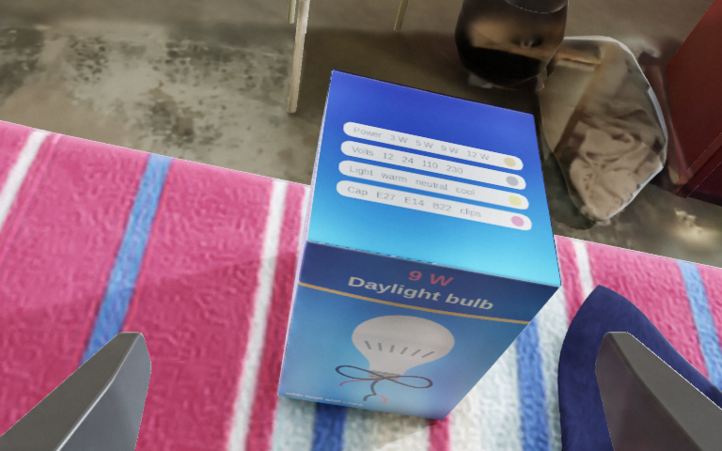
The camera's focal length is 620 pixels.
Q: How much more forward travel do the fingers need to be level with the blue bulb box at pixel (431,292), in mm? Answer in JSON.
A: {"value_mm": 47}
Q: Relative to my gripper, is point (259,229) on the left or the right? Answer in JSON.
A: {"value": "left"}
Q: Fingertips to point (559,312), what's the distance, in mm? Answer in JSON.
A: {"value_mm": 197}
